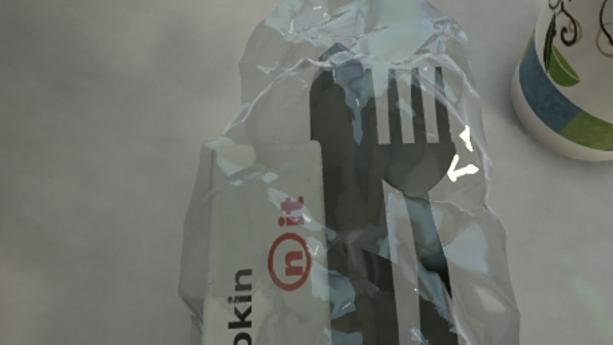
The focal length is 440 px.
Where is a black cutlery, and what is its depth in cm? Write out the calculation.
Position in the image: (311, 178)
Edges: (182, 246), (505, 246)
Size in pixels = 505 - 182 = 323 px
Actual size ≈ 7.4 cm
Depth = focal length · actual size / size in pixels = 440 · 7.4 / 323 = 10.1 cm
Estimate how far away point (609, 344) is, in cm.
14.8
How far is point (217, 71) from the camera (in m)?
0.186
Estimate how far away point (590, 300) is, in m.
0.153
